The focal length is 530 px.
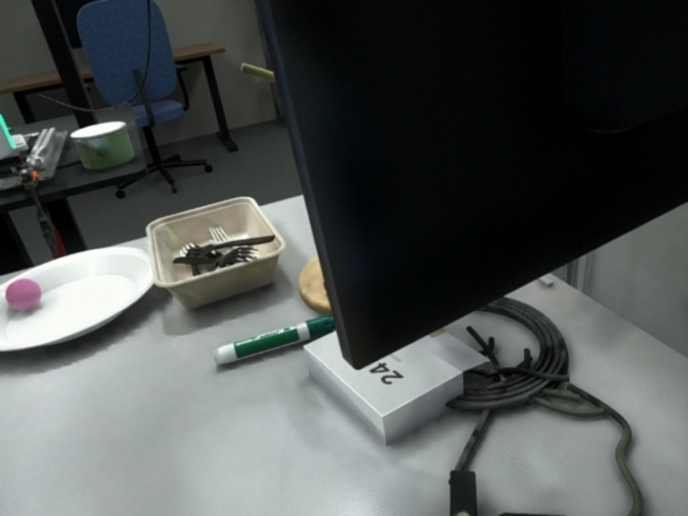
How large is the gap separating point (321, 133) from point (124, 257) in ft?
2.005

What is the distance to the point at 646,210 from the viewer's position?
12.42 inches

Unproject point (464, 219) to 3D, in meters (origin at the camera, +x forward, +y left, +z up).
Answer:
(0.245, -0.056, 0.018)

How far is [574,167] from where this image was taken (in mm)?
272

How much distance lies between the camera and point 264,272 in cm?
62.4

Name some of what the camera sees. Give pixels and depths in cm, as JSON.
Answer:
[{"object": "green tub", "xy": [121, 150], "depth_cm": 103.5}, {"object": "black plastic fork", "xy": [261, 240], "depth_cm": 62.3}, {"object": "green marker", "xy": [282, 338], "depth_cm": 52.0}, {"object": "purple ball", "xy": [15, 294], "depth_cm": 64.9}]

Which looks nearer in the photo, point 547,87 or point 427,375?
point 547,87

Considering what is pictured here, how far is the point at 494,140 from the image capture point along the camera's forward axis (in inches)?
9.42

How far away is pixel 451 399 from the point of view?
421 millimetres

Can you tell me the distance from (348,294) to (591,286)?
50.67 inches

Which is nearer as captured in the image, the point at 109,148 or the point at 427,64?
the point at 427,64

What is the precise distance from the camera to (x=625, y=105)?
0.230 meters

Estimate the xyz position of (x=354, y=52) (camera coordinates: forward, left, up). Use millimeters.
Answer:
(193, -4, 75)

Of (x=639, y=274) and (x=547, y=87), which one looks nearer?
(x=547, y=87)

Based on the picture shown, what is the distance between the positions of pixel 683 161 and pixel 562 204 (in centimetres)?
10.6

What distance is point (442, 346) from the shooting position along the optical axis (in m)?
0.451

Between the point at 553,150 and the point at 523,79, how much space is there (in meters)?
0.042

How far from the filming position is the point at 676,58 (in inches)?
9.35
